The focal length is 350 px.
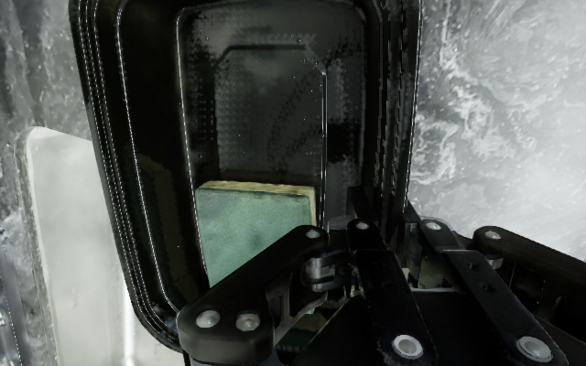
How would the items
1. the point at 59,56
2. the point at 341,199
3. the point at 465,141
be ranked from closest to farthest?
the point at 341,199, the point at 465,141, the point at 59,56

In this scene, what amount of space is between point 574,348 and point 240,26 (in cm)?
18.4

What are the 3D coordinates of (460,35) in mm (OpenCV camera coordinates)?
(97, -86, 201)

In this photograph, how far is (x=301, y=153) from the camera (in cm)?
19.6

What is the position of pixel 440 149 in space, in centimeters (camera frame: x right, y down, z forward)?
(9.8, -2.2, 22.8)

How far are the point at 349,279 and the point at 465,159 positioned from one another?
5.72 inches

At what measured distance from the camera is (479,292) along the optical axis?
0.086 metres

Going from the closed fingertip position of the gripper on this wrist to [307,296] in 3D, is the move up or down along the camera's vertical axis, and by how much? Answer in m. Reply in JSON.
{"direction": "down", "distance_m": 0.030}

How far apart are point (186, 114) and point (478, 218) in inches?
8.09

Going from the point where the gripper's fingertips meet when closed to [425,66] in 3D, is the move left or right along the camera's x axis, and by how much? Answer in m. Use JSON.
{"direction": "right", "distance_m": 0.042}

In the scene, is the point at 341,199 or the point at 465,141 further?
the point at 465,141

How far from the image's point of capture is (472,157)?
0.224 metres

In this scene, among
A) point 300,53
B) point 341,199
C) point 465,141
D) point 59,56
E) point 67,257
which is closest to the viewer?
point 300,53

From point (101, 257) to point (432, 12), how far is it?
0.519 meters

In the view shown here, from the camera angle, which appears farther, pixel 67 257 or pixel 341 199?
pixel 67 257

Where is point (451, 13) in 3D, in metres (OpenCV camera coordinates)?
(0.091, -0.098, 0.198)

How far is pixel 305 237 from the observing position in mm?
119

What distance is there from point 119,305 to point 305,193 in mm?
531

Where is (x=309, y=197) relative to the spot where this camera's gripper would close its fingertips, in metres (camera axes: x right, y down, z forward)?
(-0.030, -0.004, 0.017)

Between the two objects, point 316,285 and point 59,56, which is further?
point 59,56

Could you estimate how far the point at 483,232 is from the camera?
0.119m

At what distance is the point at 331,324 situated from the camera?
85 mm

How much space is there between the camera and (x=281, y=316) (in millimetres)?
108

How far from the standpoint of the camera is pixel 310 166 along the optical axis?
19.7cm

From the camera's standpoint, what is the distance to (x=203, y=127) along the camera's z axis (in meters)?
0.210

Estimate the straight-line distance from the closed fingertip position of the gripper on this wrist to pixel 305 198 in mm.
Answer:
35

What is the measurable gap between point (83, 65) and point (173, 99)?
1.98 inches
